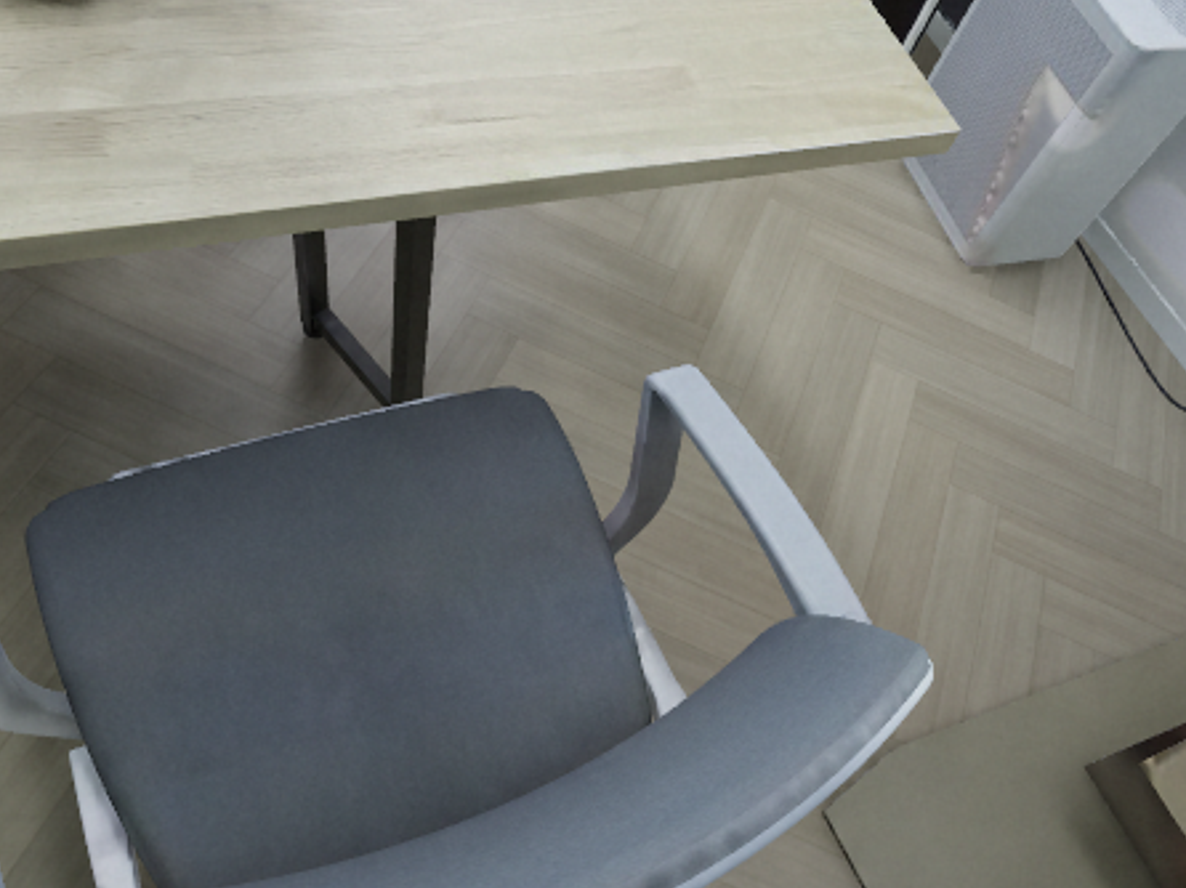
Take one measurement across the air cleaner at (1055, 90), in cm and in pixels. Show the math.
Real span ≈ 40.6 cm
Endpoints: (966, 13), (1140, 165)
Span in the image = √((1140 − 966)² + (165 − 13)²) = 231 px
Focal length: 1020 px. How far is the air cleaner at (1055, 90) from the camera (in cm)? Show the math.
Distance = focal length × real span / span in the image = 1020 × 40.6 / 231 = 179.3 cm
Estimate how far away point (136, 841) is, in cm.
73.3
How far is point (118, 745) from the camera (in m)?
0.76
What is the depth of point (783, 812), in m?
0.47
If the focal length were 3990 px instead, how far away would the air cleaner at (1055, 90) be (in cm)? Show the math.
Distance = focal length × real span / span in the image = 3990 × 40.6 / 231 = 701.3 cm
